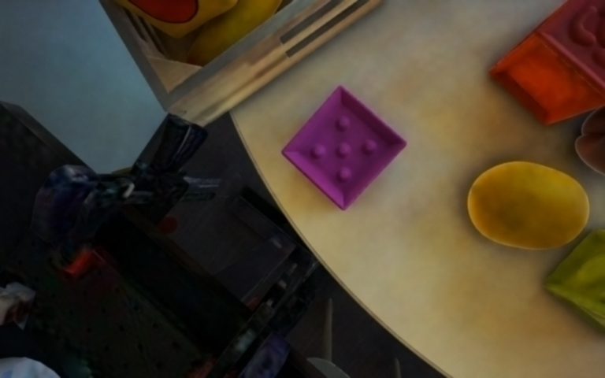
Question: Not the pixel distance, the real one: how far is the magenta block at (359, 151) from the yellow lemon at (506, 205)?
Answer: approximately 9.0 cm

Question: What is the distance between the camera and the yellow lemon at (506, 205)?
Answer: approximately 17.1 cm

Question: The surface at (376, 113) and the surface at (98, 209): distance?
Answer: approximately 25.7 cm

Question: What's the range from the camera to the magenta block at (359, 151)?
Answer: approximately 18.0 cm

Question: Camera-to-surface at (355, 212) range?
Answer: approximately 23.0 cm

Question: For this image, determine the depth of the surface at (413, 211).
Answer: approximately 22.3 cm

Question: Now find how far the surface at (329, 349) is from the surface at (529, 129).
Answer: approximately 90.7 cm

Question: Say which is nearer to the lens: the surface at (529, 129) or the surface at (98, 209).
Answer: the surface at (529, 129)

